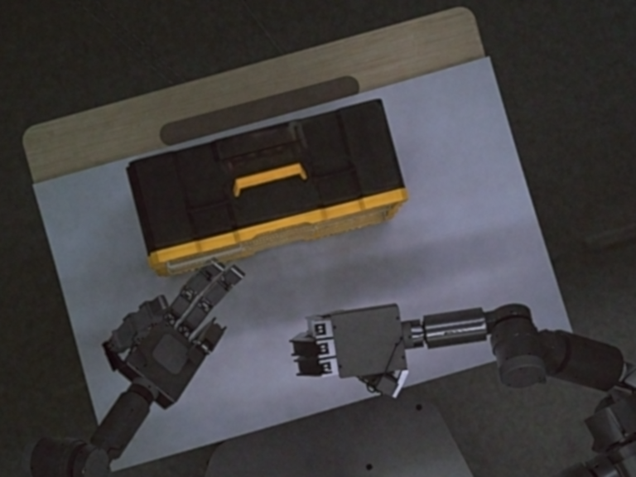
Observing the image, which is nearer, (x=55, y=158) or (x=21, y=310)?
(x=55, y=158)

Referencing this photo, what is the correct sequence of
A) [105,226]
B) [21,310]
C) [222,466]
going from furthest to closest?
[21,310] > [222,466] > [105,226]

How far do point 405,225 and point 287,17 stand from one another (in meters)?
0.942

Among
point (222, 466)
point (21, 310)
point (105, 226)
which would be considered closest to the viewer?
point (105, 226)

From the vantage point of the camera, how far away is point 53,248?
2.654m

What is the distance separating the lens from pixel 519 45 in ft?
11.449

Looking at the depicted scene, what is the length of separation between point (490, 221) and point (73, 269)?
2.296ft

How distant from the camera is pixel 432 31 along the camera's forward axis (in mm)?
2733

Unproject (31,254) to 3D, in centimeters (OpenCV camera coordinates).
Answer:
(-60.8, 3.4, 340.7)

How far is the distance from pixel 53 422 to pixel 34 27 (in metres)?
0.847

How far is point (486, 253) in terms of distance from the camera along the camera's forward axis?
105.52 inches

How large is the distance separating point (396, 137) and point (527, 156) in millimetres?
840

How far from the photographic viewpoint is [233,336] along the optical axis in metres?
2.653

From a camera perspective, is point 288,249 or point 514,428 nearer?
point 288,249

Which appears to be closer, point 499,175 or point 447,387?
point 499,175

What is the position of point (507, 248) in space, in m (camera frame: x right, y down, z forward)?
(0.317, 0.017, 2.682)

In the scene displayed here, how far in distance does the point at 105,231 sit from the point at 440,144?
1.896 ft

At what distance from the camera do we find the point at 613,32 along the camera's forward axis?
350.1 centimetres

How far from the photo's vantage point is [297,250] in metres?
2.670

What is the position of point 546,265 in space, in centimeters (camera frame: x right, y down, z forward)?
(38.3, 4.5, 268.2)

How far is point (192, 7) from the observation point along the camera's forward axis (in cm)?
346.9

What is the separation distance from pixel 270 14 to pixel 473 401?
0.941 meters

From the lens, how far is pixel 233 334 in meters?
2.653
